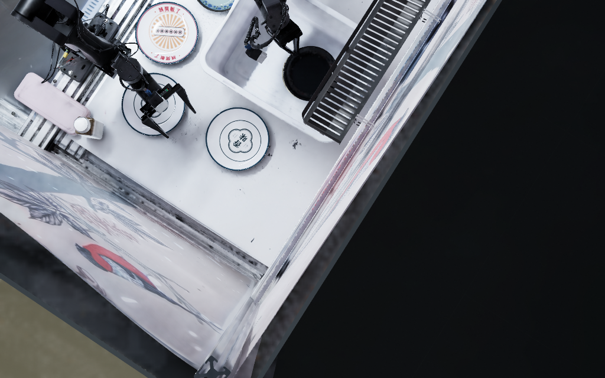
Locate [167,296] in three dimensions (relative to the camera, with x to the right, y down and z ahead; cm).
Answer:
(-21.7, 17.2, 95.5)

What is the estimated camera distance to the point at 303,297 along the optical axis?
31.45 inches

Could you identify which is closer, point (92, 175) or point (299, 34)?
point (299, 34)

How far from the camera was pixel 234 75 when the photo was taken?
168.6cm

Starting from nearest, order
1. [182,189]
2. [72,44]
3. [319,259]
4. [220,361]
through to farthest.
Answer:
1. [220,361]
2. [319,259]
3. [72,44]
4. [182,189]

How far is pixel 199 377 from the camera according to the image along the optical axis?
71.8cm

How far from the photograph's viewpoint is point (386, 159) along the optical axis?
2.891ft

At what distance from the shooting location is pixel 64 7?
128.7 centimetres

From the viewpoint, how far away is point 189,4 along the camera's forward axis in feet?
5.569

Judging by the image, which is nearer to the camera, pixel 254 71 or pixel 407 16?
pixel 407 16

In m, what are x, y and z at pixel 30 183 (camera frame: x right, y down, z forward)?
(-0.467, -0.010, 1.019)

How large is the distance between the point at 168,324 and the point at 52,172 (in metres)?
0.611

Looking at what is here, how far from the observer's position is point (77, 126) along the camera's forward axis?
1.572 metres

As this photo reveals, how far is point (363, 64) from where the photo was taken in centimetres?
135.0

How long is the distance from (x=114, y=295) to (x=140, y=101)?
100.0cm

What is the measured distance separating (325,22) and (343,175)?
0.551 metres

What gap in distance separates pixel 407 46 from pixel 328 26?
0.242 meters
